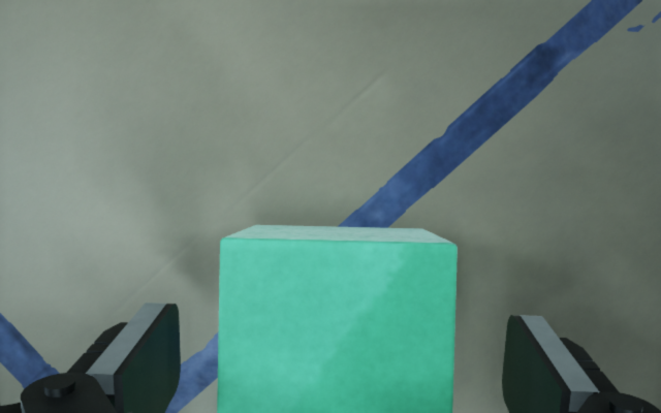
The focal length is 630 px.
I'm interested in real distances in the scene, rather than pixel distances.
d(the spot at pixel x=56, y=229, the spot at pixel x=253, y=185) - 2.2 in
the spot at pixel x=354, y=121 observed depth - 6.9 in
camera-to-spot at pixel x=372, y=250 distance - 4.9 in
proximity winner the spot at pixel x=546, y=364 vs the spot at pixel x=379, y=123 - the spot at pixel x=546, y=364
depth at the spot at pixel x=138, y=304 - 7.0 in
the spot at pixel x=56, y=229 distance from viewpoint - 7.0 in
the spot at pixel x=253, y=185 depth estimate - 6.9 in
